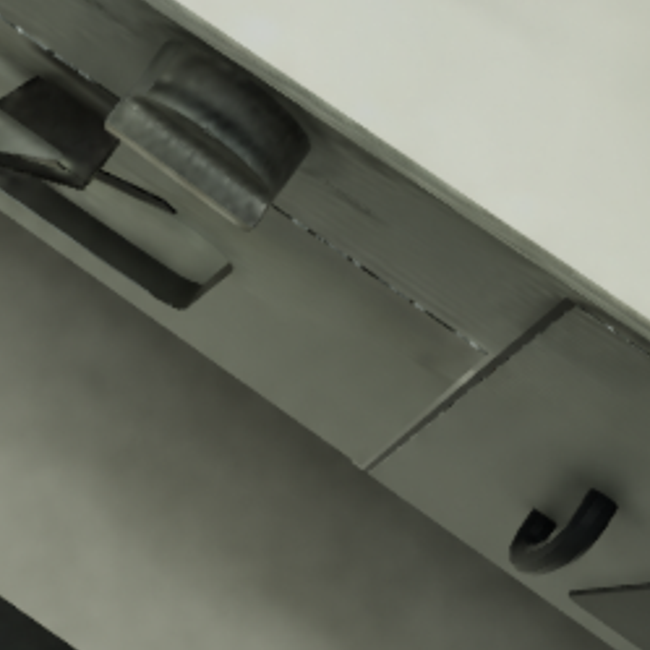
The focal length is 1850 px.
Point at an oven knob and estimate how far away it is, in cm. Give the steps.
Position in the image: (249, 142)
Edges: (138, 75), (286, 185)
Size in pixels = √((286 − 138)² + (185 − 75)²) = 184 px
True size ≈ 3.8 cm
Distance = focal length × true size ÷ size in pixels = 1850 × 3.8 ÷ 184 = 38.2 cm
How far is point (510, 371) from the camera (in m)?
0.45
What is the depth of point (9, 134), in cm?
48.4
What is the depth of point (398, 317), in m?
0.47
